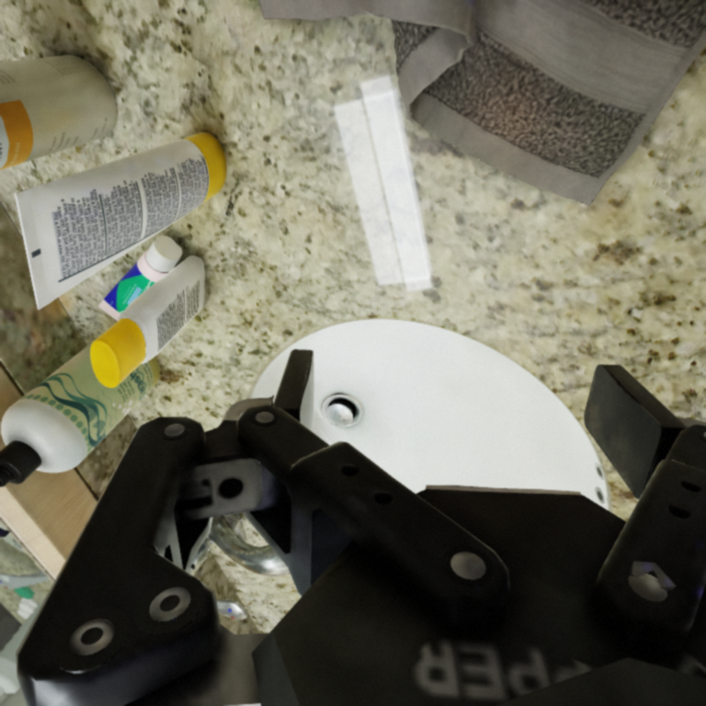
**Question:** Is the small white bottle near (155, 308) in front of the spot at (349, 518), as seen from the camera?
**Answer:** no

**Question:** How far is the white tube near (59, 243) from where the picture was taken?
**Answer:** about 9.5 inches

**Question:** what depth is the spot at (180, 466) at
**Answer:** about 3.9 inches

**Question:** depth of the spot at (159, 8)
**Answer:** about 12.2 inches

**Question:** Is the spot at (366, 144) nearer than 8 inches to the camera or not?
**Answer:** no

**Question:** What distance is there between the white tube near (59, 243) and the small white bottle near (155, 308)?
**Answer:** about 4.3 inches

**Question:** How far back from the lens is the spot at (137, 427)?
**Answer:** about 21.4 inches

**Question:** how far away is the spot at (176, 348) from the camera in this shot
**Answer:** about 18.2 inches

